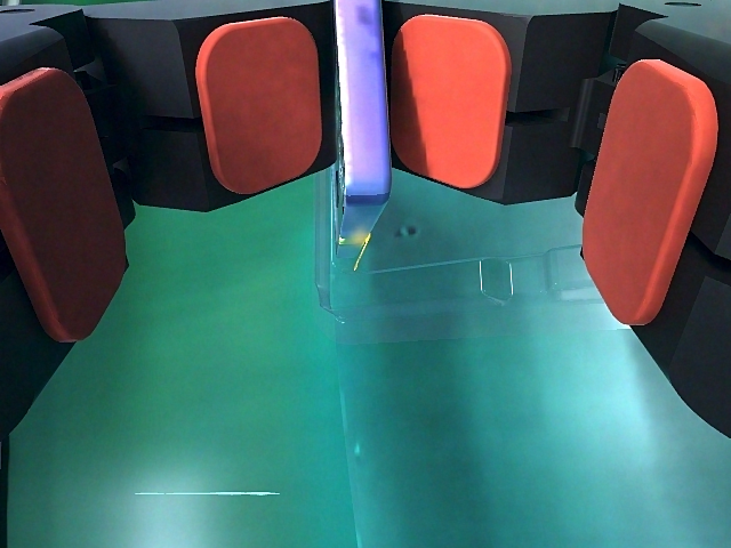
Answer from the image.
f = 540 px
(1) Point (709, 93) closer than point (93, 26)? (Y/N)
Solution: Y
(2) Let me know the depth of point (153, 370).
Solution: ~0.330m
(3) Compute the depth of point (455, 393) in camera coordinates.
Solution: ~0.230m
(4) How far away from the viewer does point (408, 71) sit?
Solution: ~0.119m
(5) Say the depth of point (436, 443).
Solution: ~0.230m
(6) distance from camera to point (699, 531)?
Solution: ~0.181m
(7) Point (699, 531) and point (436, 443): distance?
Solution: ~0.096m
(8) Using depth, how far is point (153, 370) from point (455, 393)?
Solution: ~0.196m
